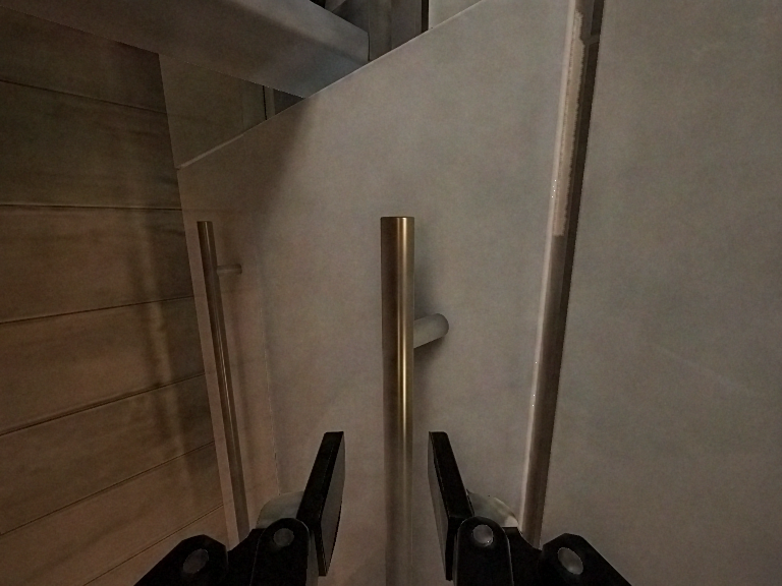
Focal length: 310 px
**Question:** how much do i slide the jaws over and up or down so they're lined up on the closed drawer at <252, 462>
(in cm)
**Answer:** left by 16.4, then down by 19.1

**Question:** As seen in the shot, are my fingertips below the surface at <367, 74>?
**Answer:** yes

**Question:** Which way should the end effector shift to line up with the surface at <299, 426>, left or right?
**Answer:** left

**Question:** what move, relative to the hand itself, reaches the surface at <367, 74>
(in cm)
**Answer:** left by 0.9, then up by 15.3, then forward by 5.5

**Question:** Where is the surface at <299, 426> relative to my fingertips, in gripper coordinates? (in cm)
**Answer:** left by 7.3, then down by 7.7, then forward by 12.1

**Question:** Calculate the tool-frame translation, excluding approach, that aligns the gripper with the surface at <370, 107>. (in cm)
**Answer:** left by 0.8, then up by 13.9

